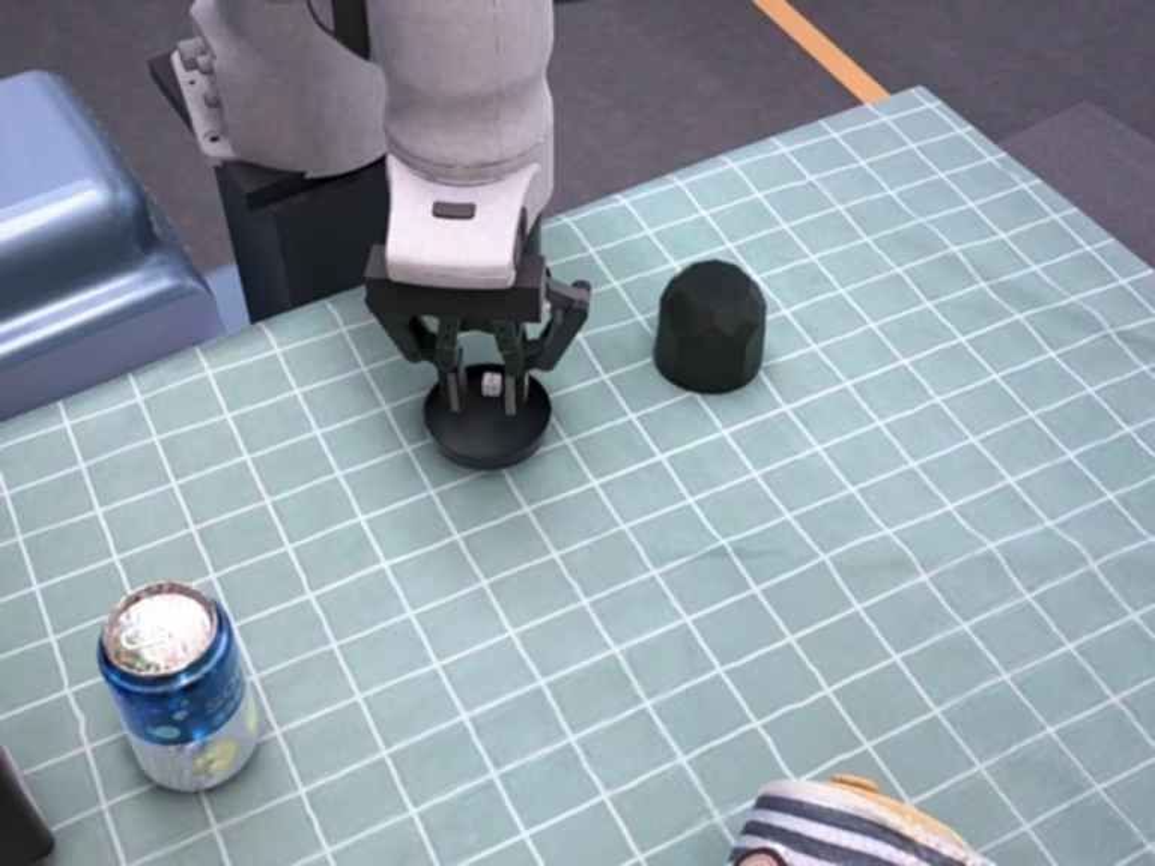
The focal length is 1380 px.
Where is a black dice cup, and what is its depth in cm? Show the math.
Position in the image: (718, 298)
Edges: (700, 393), (722, 261)
Size in the image = √((722 − 700)² + (393 − 261)²) = 134 px
True size ≈ 8.8 cm
Distance = focal length × true size / size in the image = 1380 × 8.8 / 134 = 90.6 cm
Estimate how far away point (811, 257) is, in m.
1.01
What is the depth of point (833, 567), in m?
0.82
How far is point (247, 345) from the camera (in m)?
0.94
